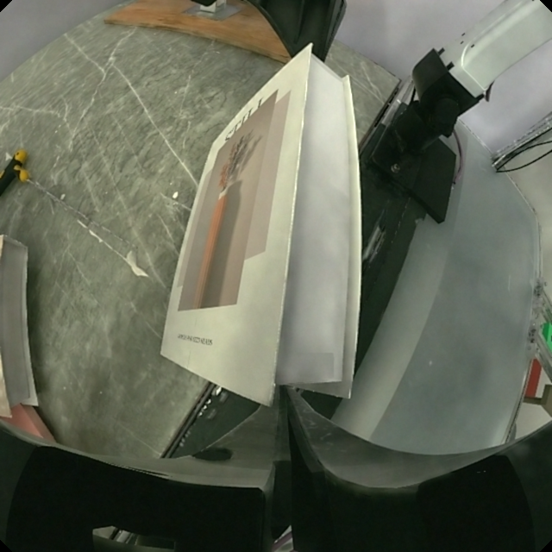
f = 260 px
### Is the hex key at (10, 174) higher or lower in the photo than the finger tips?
Higher.

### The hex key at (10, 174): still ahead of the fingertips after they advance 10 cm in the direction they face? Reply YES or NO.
YES.

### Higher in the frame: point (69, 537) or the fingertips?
The fingertips.

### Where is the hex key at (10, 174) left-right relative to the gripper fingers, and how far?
Left: 34.3 cm.

